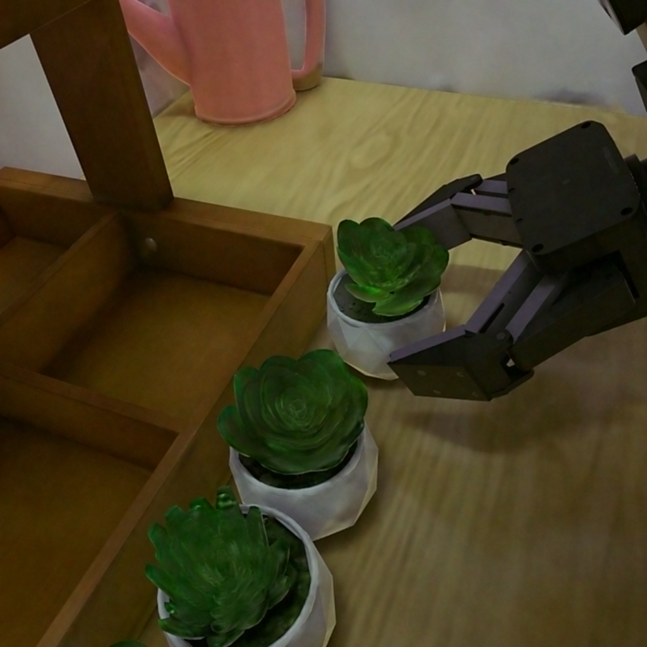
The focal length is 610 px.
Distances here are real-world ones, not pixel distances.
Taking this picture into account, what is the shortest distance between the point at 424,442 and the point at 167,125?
413 millimetres

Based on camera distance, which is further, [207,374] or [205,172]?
[205,172]

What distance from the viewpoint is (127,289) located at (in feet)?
1.298

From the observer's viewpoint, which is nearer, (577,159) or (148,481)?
(148,481)

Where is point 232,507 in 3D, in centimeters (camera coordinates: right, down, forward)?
(-3.1, 6.2, 20.5)

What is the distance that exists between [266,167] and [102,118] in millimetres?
178

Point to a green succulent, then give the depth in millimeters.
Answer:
(384, 261), 294 millimeters

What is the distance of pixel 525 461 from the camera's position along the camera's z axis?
288mm

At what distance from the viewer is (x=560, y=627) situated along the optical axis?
0.236 m

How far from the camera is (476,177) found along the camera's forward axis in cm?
32.9

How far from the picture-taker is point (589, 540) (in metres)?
0.259

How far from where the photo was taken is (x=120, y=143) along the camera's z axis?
349 mm

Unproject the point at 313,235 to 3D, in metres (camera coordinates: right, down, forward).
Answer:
(-0.006, -0.050, 0.344)

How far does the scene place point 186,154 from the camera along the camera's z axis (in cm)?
52.8

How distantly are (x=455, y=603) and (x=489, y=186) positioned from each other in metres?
0.204

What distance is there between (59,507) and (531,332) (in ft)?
0.744

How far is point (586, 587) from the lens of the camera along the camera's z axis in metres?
0.246
